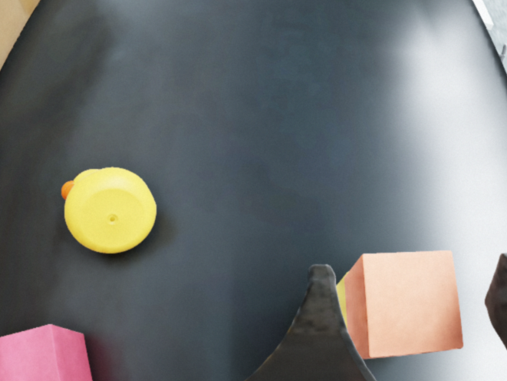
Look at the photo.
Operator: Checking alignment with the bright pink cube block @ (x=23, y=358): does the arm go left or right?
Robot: left
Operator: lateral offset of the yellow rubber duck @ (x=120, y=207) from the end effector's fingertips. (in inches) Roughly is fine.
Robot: 5 inches to the left
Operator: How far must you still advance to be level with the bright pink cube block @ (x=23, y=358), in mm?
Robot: 5 millimetres
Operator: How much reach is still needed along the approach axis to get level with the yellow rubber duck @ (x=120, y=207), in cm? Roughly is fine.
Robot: 7 centimetres
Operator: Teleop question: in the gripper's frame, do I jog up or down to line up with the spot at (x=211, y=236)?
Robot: down
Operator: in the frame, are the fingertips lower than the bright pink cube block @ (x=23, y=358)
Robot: no
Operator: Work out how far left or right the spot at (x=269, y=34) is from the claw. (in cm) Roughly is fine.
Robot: 5 centimetres to the left
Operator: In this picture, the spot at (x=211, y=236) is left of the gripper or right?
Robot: left
